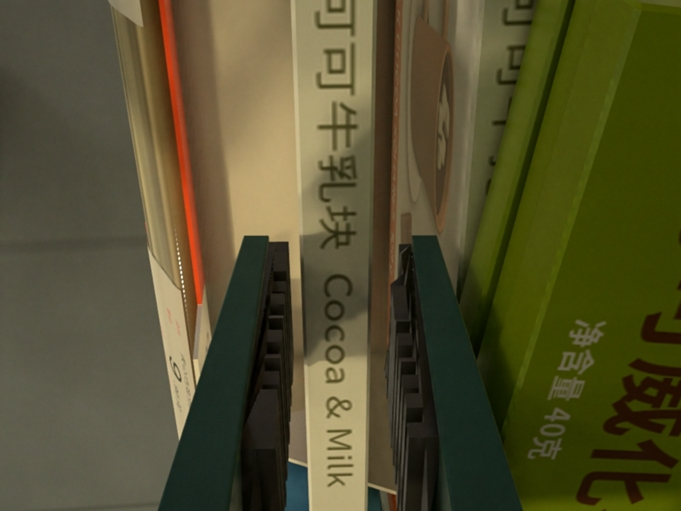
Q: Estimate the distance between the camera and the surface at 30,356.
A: Approx. 1.823 meters
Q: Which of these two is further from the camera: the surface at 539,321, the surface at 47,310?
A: The surface at 47,310
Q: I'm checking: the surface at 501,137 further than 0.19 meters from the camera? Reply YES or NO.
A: NO
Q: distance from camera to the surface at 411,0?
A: Approx. 0.164 meters
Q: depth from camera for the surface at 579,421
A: Approx. 0.108 meters
